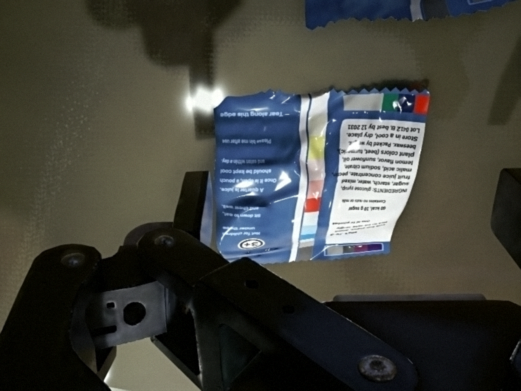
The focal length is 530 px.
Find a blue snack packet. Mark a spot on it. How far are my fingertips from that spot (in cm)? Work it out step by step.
Where the fingertips would meet: pixel (345, 179), depth ~ 17.3 cm
Blue snack packet: pixel (344, 163), depth ~ 17.0 cm
Forward = object depth - fingertip depth = 17.0 - 17.3 = -0.3 cm
Right of the fingertips ~ 0.0 cm
Down from the fingertips ~ -0.5 cm
Straight-line distance = sqrt(forward**2 + right**2 + down**2) = sqrt((-0.3)**2 + 0.0**2 + (-0.5)**2) = 0.6 cm
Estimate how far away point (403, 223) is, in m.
0.20
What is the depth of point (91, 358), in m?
0.10
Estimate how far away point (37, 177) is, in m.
0.18
